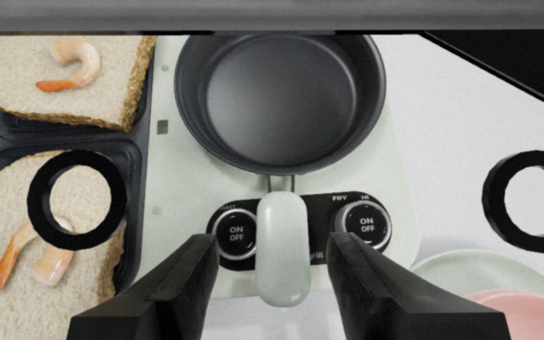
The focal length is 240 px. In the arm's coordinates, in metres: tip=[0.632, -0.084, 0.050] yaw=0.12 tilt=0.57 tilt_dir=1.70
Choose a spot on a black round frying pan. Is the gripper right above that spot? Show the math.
Black round frying pan: at (305, 105)
Going straight down, the gripper lands at: (272, 248)
Gap right in the picture ≈ 0.029 m
Gap up in the picture ≈ 0.119 m
Picture right, in the arm's axes = (cos(yaw), sin(yaw)) = (cos(0.12), sin(0.12)) = (0.993, 0.120)
Picture up, in the arm's axes = (-sin(yaw), cos(yaw)) = (-0.120, 0.993)
Move = gap right × picture right + gap up × picture up = 0.029 × (0.993, 0.120) + 0.119 × (-0.120, 0.993) = (0.015, 0.122) m
New position = tip + move = (0.632, -0.084) + (0.015, 0.122) = (0.647, 0.038) m
Distance to move = √(0.015² + 0.122²) = 0.123 m
Lined up (within 0.02 m)? 0.123 ≥ 0.02, so no
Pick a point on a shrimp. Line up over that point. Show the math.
Shrimp: at (54, 259)
Going straight down, the gripper lands at: (272, 248)
Gap right in the picture ≈ -0.132 m
Gap up in the picture ≈ -0.006 m
Picture right, in the arm's axes = (cos(yaw), sin(yaw)) = (cos(0.12), sin(0.12)) = (0.993, 0.120)
Picture up, in the arm's axes = (-sin(yaw), cos(yaw)) = (-0.120, 0.993)
Move = gap right × picture right + gap up × picture up = -0.132 × (0.993, 0.120) + (-0.006) × (-0.120, 0.993) = (-0.130, -0.022) m
New position = tip + move = (0.632, -0.084) + (-0.130, -0.022) = (0.502, -0.106) m
Distance to move = √((-0.130)² + (-0.022)²) = 0.132 m
Already lined up (within 0.02 m)? 0.132 ≥ 0.02, so no
